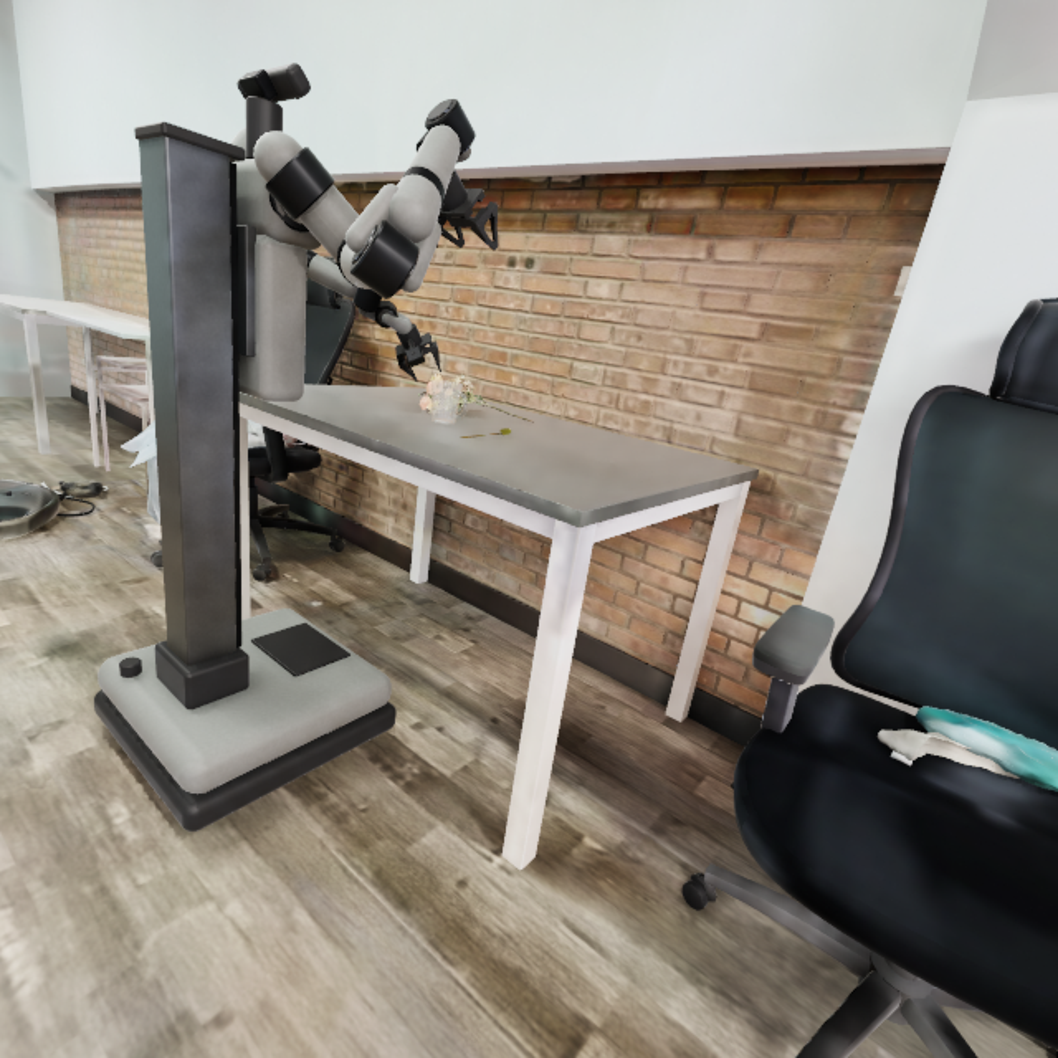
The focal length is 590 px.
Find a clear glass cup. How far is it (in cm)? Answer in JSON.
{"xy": [447, 395], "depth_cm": 142.7}
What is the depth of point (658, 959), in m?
1.038
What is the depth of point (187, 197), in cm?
93.7
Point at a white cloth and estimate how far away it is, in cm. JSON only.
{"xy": [900, 743], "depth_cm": 92.3}
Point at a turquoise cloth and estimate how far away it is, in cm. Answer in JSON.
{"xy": [996, 739], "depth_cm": 91.9}
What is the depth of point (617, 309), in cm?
169.3
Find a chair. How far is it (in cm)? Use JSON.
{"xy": [915, 886], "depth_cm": 70.2}
